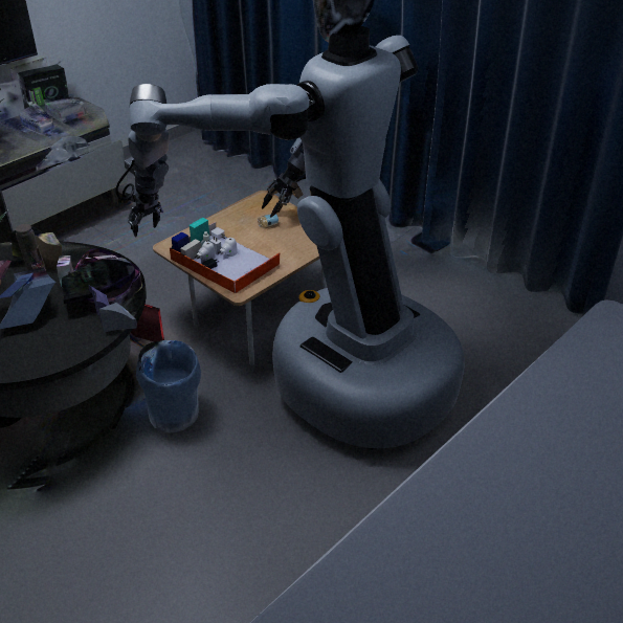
viewer distance to the dark box at pixel (56,75) = 10.9 feet.
viewer distance to the point at (388,566) = 5.5 feet.
viewer distance to the bin at pixel (165,384) = 7.7 feet.
viewer distance to the point at (81,124) = 10.9 feet.
